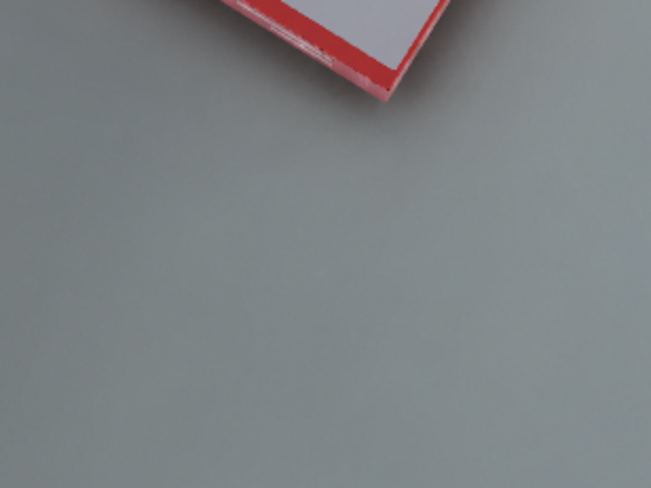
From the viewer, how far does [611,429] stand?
0.708m

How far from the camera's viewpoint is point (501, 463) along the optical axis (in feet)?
2.319

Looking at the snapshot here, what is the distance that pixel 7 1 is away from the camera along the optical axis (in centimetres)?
71.2

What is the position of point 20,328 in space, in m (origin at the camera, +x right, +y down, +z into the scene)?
(-0.046, 0.013, 0.707)

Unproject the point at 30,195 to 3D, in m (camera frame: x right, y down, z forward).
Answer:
(-0.044, -0.007, 0.709)

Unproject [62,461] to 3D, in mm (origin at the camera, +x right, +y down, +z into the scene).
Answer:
(-39, 32, 706)

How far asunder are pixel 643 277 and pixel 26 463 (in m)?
0.097

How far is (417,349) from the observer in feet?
2.324

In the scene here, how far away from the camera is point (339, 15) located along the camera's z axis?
0.698m

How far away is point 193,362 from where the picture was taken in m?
0.707

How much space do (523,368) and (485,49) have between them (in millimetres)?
49

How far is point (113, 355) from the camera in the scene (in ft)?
2.321

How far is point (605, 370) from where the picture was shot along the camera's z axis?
70.9cm

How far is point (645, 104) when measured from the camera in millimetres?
713

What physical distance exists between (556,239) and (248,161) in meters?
0.048
